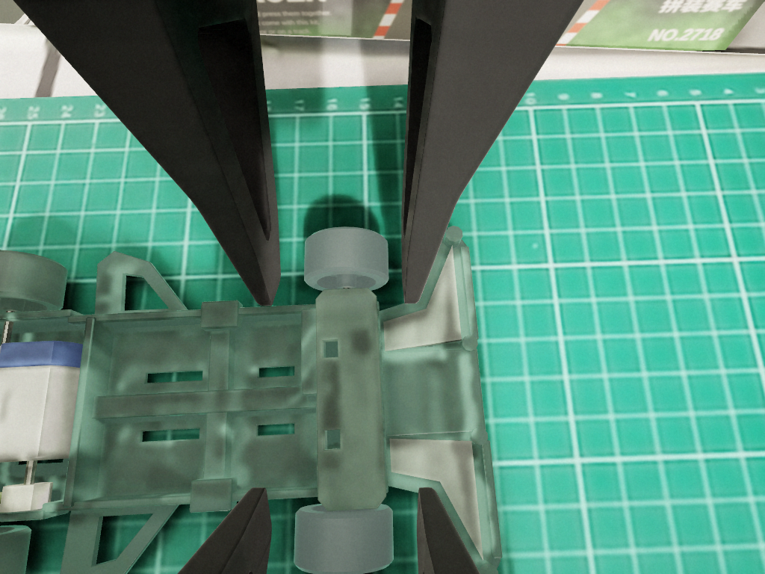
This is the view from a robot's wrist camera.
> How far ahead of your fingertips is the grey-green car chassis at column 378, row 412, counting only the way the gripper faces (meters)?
About 0.012 m
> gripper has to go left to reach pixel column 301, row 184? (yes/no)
Yes
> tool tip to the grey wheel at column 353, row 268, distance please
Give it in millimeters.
About 52 mm
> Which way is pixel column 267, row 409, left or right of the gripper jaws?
Left
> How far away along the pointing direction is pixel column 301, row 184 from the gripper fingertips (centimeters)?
About 6.8 cm
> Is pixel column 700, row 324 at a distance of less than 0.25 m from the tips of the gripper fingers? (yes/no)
Yes
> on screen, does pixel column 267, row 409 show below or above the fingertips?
Above
